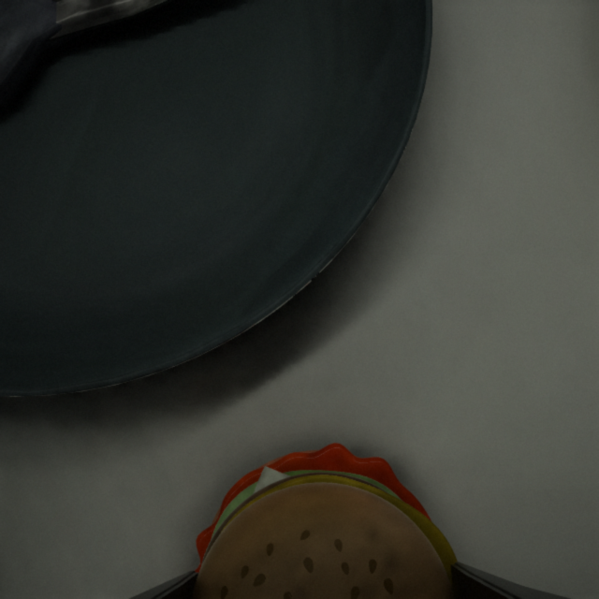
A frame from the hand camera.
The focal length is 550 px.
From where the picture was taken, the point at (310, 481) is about 14.5 centimeters away.
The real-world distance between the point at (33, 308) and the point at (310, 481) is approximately 11.8 centimeters.
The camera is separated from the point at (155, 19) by 21.2 centimeters.
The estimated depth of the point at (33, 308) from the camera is 19.5 centimeters.
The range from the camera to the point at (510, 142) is 20.8 centimeters.
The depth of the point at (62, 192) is 20.2 centimeters.
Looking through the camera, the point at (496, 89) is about 21.2 centimeters away.
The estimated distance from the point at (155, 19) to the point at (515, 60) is 14.0 centimeters.
